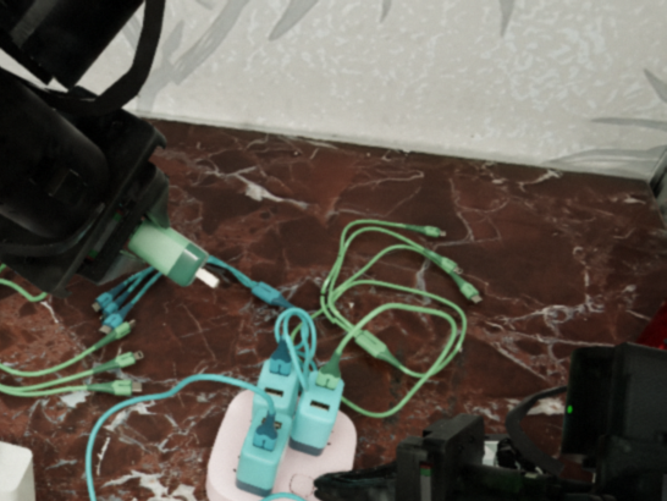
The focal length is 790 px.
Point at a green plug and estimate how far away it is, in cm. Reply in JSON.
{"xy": [152, 237], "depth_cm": 50.5}
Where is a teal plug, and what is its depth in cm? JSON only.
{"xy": [321, 397], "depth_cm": 54.0}
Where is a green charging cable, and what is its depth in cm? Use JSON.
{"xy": [469, 291], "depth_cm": 72.5}
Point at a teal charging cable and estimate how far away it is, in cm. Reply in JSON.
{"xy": [274, 297], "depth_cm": 68.6}
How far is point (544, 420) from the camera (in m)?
0.646
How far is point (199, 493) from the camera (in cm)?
56.5
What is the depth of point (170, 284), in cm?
69.7
